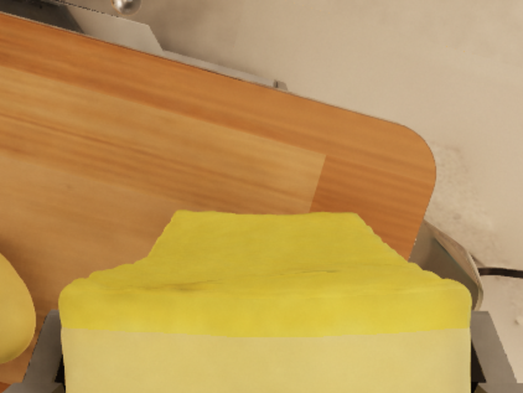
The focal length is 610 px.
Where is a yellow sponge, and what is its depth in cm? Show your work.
Position in the image: (296, 320)
Edges: (61, 342), (470, 342)
Apparent size = 470 − 61 = 409 px
Physical size ≈ 5.6 cm
Distance from the camera = focal length × physical size / apparent size = 610 × 5.6 / 409 = 8.4 cm
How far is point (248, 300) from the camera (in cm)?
8.2
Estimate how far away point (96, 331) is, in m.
0.08
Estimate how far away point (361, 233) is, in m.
0.15
